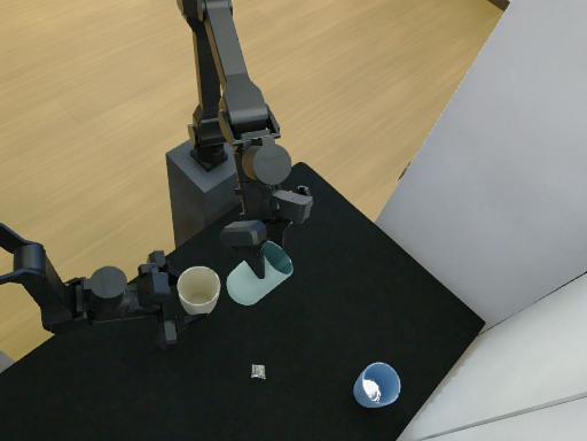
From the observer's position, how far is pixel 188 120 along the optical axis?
86.27 inches

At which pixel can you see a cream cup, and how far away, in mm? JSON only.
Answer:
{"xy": [202, 279], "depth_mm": 916}

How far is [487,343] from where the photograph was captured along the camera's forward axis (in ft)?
3.395

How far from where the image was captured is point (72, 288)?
31.15 inches

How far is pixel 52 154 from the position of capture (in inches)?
77.59

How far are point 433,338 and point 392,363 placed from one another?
0.124 meters

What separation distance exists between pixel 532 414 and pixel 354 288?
598 mm

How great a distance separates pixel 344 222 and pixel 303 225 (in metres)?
0.111

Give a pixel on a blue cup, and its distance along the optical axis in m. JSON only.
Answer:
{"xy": [378, 384], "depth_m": 0.982}

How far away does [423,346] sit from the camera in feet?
3.501

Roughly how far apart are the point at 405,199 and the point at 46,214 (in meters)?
1.436

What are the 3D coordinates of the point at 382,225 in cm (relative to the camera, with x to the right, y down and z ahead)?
(23.5, 1.4, 122.7)

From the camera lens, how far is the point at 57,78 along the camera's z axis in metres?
2.185

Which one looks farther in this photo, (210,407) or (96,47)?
(96,47)

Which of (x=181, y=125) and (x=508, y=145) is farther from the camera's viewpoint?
(x=181, y=125)

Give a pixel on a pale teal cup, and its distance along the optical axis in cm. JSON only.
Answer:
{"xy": [274, 275], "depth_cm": 74.5}

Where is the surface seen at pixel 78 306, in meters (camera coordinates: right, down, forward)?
(-0.357, 0.142, 0.771)

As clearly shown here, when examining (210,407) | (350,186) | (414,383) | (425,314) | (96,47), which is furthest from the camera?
(96,47)

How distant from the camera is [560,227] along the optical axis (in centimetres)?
85.1

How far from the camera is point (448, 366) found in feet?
3.452
